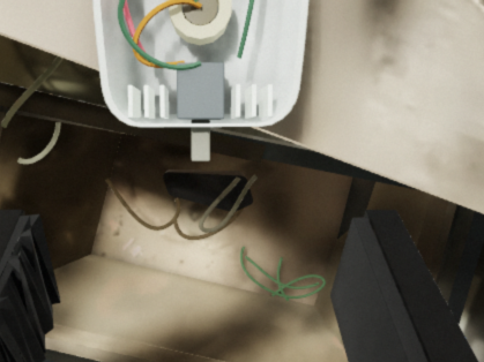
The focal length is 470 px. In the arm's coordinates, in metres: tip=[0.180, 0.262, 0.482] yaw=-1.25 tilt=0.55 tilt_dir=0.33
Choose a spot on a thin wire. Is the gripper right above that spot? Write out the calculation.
Thin wire: pixel (121, 10)
Spot straight below the gripper: (195, 145)
Gap right in the picture ~ -0.018 m
Gap up in the picture ~ 0.057 m
Picture right, in the arm's axes = (cos(yaw), sin(yaw)) = (cos(-1.25), sin(-1.25)) = (0.315, -0.949)
Picture up, in the arm's axes = (-sin(yaw), cos(yaw)) = (0.949, 0.315)
Move = gap right * picture right + gap up * picture up = -0.018 * (0.315, -0.949) + 0.057 * (0.949, 0.315) = (0.048, 0.035) m
Target = tip + move = (0.180, 0.262) + (0.048, 0.035) = (0.228, 0.297) m
Length of the move = sqrt(0.048**2 + 0.035**2) = 0.059 m
Lined up (within 0.02 m)? 0.059 >= 0.02, so no
